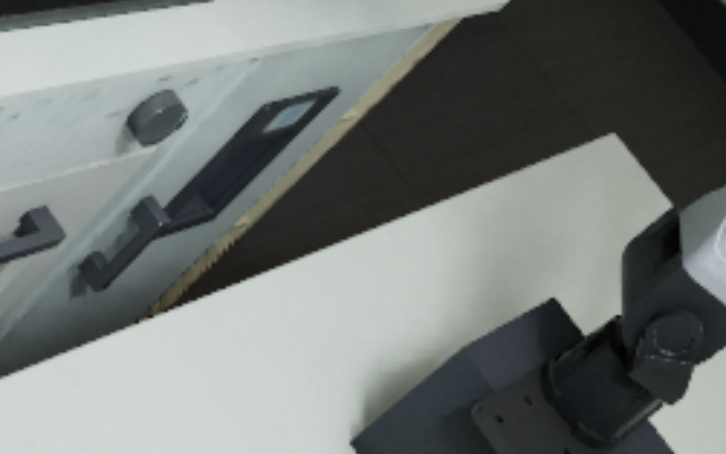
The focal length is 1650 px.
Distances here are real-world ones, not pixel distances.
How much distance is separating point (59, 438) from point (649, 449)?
40.5 centimetres

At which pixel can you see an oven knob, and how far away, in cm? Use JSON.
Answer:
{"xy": [169, 105], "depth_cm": 107.1}

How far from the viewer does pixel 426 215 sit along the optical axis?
1344 millimetres

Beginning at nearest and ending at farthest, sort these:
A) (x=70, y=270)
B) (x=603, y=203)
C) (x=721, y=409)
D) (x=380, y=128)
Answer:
1. (x=70, y=270)
2. (x=721, y=409)
3. (x=603, y=203)
4. (x=380, y=128)

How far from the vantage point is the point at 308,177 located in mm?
2101

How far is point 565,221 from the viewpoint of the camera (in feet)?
4.92

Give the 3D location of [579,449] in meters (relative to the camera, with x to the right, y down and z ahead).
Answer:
(0.137, 0.140, 1.045)

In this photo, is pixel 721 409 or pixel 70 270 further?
pixel 721 409

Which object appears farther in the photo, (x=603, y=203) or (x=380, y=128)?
(x=380, y=128)

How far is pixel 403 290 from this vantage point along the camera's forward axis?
4.110 feet

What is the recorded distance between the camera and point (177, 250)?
1462 mm

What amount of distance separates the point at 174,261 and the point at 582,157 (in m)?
0.41

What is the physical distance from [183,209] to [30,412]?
467 millimetres

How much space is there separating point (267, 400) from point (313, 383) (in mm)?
52

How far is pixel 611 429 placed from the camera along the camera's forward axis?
3.444 ft

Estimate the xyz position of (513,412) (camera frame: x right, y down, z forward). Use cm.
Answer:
(9.3, 11.4, 102.2)

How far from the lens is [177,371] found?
1029 mm

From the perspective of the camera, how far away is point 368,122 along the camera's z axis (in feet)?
7.51
